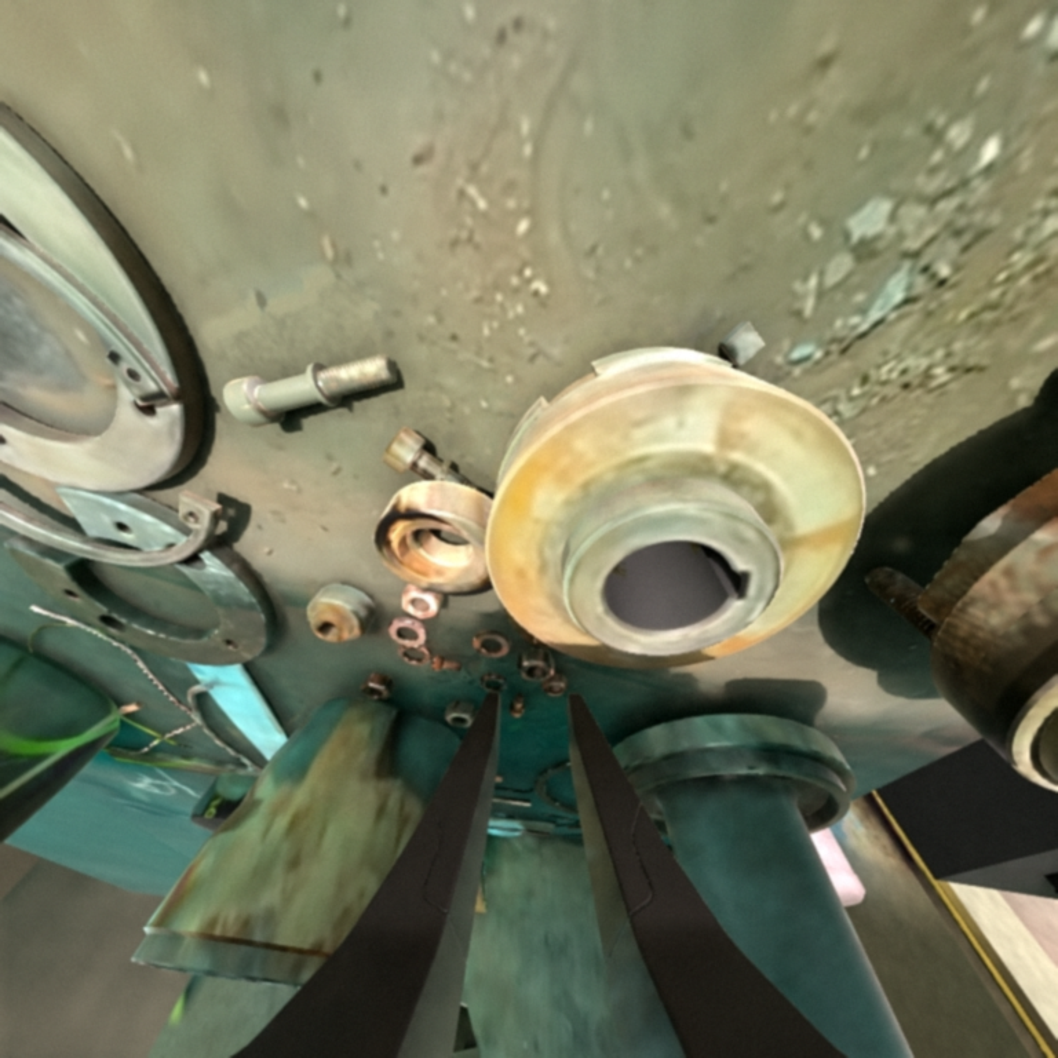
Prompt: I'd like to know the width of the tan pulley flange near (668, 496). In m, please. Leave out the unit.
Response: 0.059

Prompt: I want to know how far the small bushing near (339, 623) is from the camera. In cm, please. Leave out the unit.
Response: 10.2

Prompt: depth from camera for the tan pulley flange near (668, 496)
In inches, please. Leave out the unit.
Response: 1.6

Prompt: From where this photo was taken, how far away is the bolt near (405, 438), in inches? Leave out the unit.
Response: 2.8

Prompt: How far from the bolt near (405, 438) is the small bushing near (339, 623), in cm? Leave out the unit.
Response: 6.7

